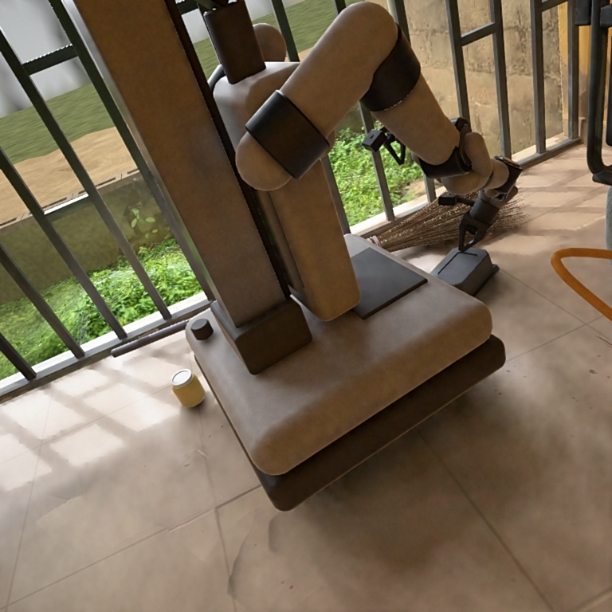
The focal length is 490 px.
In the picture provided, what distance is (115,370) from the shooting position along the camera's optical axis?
4.478 feet

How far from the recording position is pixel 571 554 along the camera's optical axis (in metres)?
0.661

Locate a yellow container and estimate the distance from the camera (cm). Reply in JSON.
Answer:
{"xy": [192, 393], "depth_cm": 112.0}

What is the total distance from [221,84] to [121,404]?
836 mm

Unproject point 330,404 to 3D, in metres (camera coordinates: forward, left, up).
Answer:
(0.748, -0.037, -0.151)

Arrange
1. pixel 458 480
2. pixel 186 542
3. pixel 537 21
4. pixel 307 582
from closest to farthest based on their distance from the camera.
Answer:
1. pixel 307 582
2. pixel 458 480
3. pixel 186 542
4. pixel 537 21

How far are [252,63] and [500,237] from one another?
88.6 cm

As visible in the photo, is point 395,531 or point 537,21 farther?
point 537,21

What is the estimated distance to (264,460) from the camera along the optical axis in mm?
725

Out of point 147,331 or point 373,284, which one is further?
point 147,331

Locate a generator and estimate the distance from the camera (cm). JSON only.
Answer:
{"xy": [602, 9], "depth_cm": 82.3}

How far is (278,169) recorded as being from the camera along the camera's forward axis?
0.603m

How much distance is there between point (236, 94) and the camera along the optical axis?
683mm

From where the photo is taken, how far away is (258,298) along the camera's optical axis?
81.4 cm

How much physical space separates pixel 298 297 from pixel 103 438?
615 mm

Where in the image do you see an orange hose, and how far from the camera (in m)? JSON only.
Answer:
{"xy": [593, 299], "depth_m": 0.720}

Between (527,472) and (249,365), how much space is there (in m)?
0.480

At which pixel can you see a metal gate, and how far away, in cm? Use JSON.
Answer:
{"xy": [31, 91], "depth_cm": 107.7}

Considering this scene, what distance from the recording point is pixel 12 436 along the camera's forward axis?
126.4 centimetres

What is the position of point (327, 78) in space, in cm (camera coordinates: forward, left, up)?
(56.2, -2.4, 26.3)

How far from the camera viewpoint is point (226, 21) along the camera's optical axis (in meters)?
0.645
